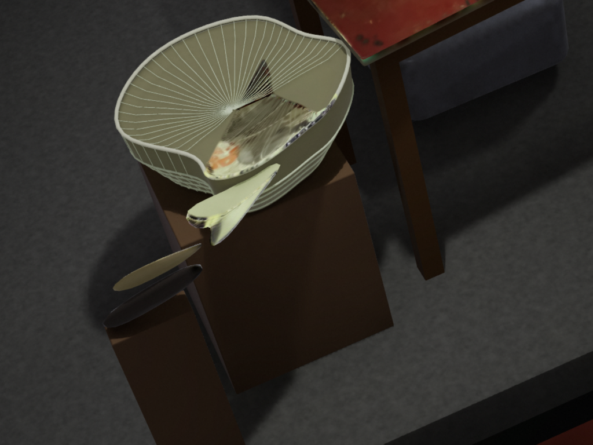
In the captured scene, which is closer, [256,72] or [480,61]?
[256,72]

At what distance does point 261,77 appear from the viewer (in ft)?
11.809

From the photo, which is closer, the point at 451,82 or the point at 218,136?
the point at 218,136

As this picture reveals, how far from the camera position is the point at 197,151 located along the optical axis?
346.4cm

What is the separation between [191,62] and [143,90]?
12.6 centimetres

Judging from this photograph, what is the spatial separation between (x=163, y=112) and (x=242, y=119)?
0.579ft

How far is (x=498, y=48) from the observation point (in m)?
4.216

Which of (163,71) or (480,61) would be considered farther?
(480,61)

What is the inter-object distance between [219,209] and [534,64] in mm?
1281

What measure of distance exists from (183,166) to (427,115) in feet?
3.254

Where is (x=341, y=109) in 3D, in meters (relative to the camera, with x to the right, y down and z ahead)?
(0.094, -0.233, 3.490)

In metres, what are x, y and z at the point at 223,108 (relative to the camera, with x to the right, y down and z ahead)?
(-0.154, -0.241, 3.573)

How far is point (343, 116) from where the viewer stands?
138.02 inches

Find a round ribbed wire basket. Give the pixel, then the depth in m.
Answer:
[247, 121], 3.529 m

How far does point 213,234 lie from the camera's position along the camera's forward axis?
3.303m

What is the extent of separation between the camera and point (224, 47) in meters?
3.671

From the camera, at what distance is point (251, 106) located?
3561 mm

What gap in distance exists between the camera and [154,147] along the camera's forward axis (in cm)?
346.3
